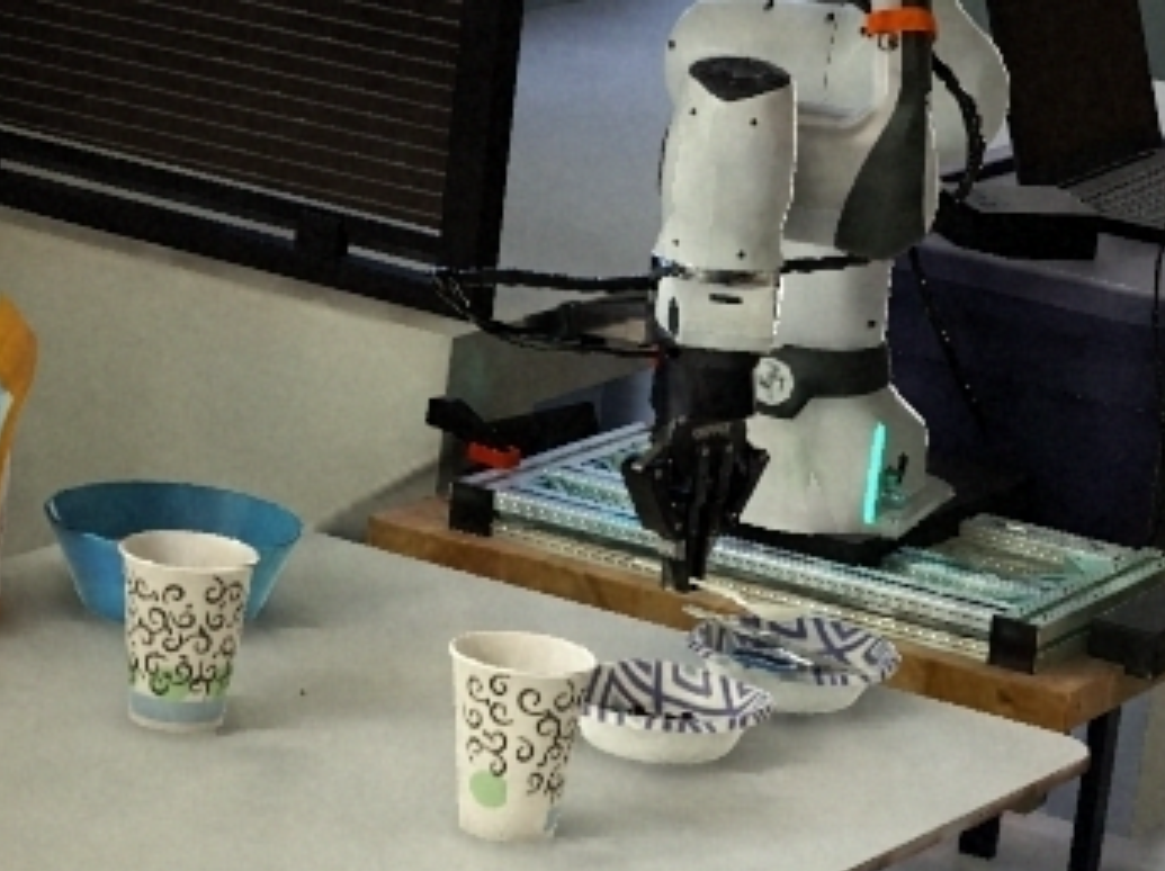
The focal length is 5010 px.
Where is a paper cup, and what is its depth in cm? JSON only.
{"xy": [498, 676], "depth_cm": 306.8}
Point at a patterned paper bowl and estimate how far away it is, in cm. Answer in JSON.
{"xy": [663, 744], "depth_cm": 328.5}
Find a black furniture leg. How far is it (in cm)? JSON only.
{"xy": [1092, 808], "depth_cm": 522.0}
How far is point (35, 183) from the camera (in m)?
4.243
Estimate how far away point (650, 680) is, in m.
3.390
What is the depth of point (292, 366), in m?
4.098
